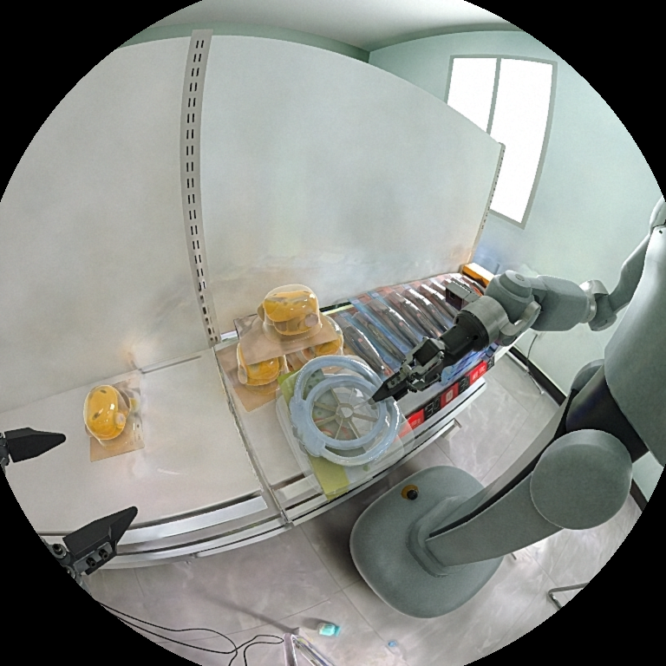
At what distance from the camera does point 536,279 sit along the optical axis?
1.085ft

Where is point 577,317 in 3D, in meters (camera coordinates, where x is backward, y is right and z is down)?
(-0.329, 0.506, -0.031)

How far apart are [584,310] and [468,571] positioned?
0.835 meters

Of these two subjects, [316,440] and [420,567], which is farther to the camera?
[420,567]

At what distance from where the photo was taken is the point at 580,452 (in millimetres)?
138

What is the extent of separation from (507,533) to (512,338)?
1.131 feet

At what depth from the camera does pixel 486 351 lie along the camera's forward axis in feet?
1.627

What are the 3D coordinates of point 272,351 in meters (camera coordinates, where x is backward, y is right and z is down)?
(-0.380, -0.095, 0.029)

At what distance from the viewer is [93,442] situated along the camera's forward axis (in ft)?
0.818

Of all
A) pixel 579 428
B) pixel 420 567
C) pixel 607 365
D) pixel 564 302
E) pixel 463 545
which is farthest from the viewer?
pixel 420 567

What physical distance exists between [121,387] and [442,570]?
927 mm

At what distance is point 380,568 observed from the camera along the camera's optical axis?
48.9cm

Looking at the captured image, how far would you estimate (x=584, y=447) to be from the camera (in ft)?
0.450

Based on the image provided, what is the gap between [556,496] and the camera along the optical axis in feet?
0.504

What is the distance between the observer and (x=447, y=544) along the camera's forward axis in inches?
15.64

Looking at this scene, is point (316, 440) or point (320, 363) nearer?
point (316, 440)

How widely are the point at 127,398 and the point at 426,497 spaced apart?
34.67 inches
